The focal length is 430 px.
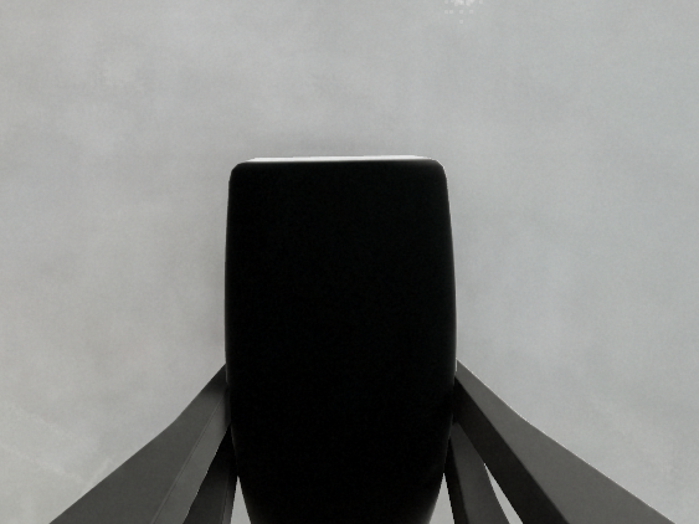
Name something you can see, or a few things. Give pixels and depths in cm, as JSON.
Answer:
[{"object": "black board eraser", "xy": [325, 236], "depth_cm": 8.9}]

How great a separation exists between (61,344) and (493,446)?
0.173 m

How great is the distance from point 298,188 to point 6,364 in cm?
16.8

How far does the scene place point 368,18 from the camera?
0.487 ft

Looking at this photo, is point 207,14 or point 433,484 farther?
point 207,14

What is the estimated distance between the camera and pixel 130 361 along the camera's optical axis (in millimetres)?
177

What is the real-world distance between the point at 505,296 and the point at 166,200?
13.9 centimetres

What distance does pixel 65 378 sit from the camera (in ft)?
0.582

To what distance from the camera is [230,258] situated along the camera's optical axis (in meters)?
0.094

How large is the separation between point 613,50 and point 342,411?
0.155 meters

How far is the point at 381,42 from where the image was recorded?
0.495 feet

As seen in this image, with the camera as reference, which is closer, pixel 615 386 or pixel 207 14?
pixel 207 14

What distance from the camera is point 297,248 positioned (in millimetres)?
89

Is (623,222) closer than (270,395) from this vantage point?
No

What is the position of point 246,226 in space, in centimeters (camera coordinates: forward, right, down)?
(9.2, -2.2, -0.8)

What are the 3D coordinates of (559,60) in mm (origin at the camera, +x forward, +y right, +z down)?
(156, 73, -71)

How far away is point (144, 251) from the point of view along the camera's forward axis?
165mm

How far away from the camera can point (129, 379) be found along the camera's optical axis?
0.588ft
